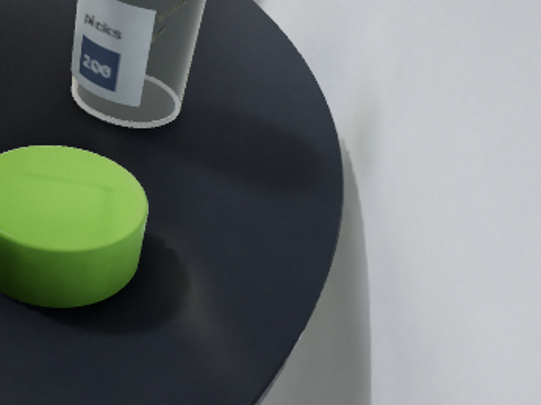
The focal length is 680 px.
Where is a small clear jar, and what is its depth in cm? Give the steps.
Position in the image: (110, 52)
Endpoints: (73, 40), (193, 51)
Size in the image = sqrt((193 - 73)**2 + (51 - 40)**2) = 121 px
Actual size ~ 4.5 cm
Depth = focal length * actual size / size in the image = 680 * 4.5 / 121 = 25.3 cm
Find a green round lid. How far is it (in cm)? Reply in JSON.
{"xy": [30, 229], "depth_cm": 18.0}
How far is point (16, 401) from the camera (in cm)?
16.7
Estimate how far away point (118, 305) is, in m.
0.199
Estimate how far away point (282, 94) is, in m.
0.330
